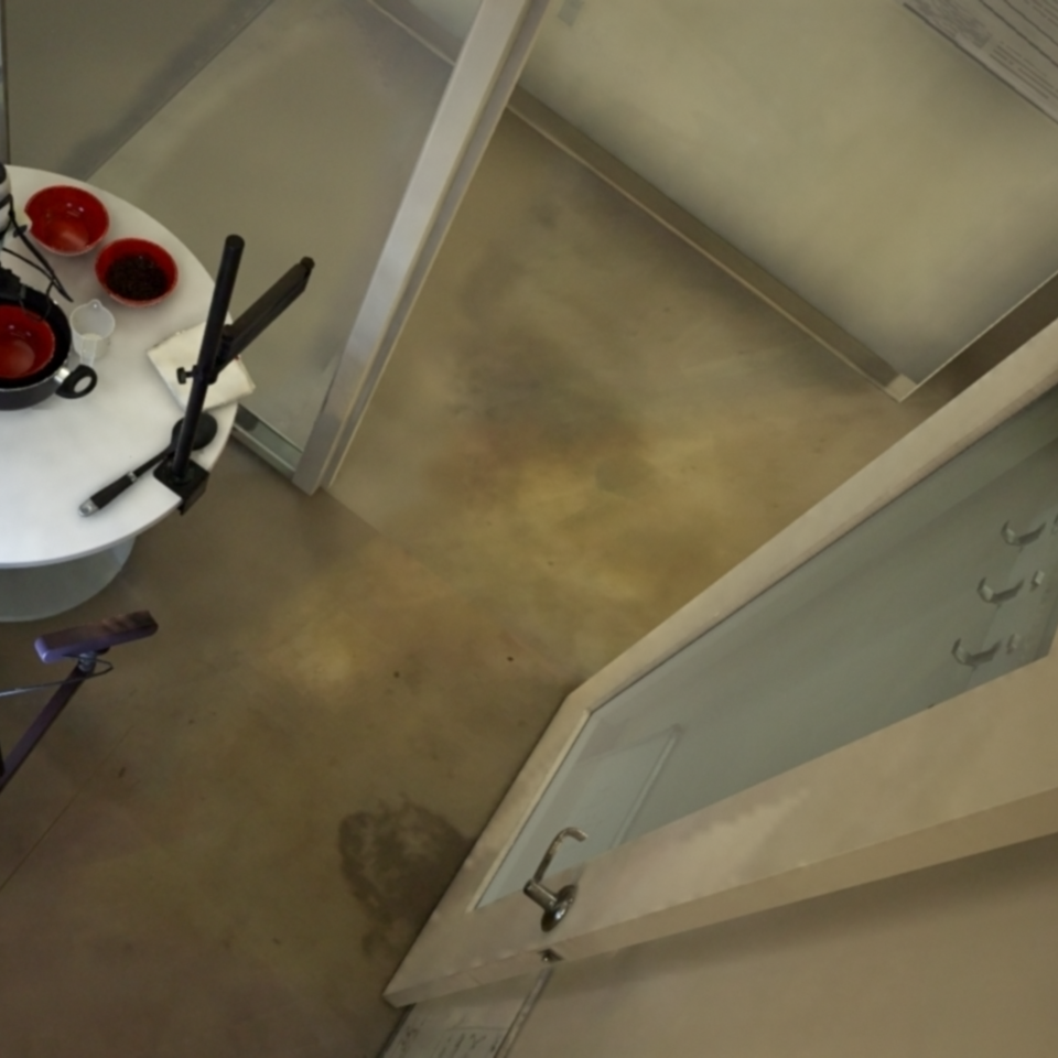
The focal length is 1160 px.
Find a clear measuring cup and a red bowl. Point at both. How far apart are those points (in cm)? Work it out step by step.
Clear measuring cup: at (93, 336), depth ~ 232.0 cm
Red bowl: at (67, 225), depth ~ 240.5 cm
Difference across the image ~ 25.7 cm
Depth difference = 240.5 - 232.0 = 8.5 cm
Distance = sqrt(difference across the image**2 + depth difference**2) = sqrt(25.7**2 + 8.5**2) = 27.1 cm
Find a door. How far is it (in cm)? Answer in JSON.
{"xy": [670, 798], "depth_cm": 179.4}
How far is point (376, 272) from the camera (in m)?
2.35
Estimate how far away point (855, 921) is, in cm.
133.2
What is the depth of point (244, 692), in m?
2.86
